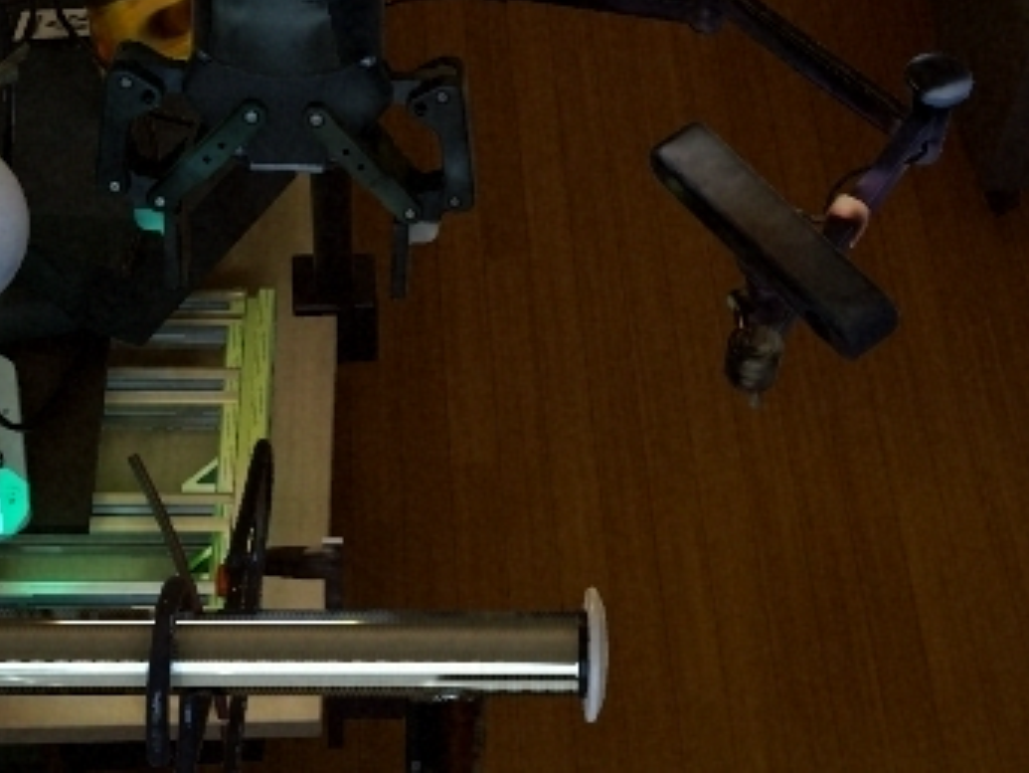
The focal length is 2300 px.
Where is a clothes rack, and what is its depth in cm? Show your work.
Pixel: (287, 649)
Endpoints: (245, 695), (605, 676)
Size in the image = √((605 - 245)² + (695 - 676)²) = 361 px
Physical size ≈ 10.5 cm
Depth = focal length · physical size / size in the image = 2300 · 10.5 / 361 = 66.9 cm
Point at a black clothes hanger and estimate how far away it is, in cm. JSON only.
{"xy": [252, 580], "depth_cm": 92.6}
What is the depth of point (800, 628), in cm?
256.7
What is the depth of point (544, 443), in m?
2.703
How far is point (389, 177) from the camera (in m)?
0.925
